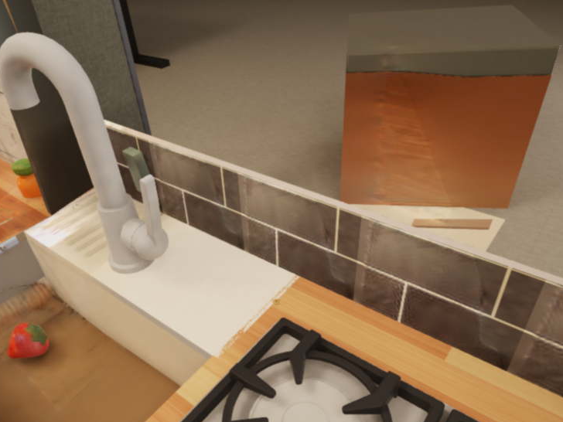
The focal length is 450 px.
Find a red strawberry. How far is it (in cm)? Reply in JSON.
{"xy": [23, 333], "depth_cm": 49.9}
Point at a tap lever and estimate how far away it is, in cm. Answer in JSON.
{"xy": [158, 243], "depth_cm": 41.6}
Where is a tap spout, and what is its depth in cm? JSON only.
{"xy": [69, 73], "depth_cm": 35.0}
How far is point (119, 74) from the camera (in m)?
1.11
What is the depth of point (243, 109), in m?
2.15
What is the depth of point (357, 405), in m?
0.29
